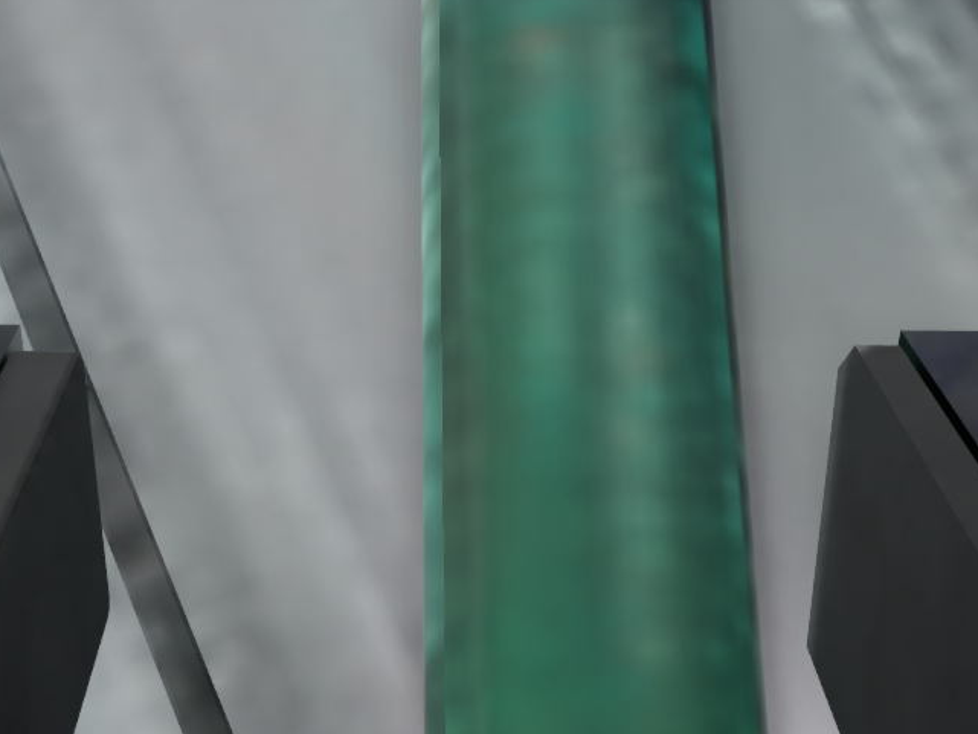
**Find the gripper displacement, left-right and up-down in the camera view, that aligns it with point [362, 550]. No need to be exact.**
left: 1cm; down: 2cm

**In the wrist camera image, does the gripper need to move up or down to point straight at the green rectangular block located at [542, 562]?**
down

**How much does the wrist need to advance for the fingertips to be even with point [193, 371]? No need to be exact.**
4cm

**fingertips—point [118, 176] distance? No need to be exact.**
5cm

**distance left right from fingers to point [193, 371]? No need to be exact.**
left: 2cm

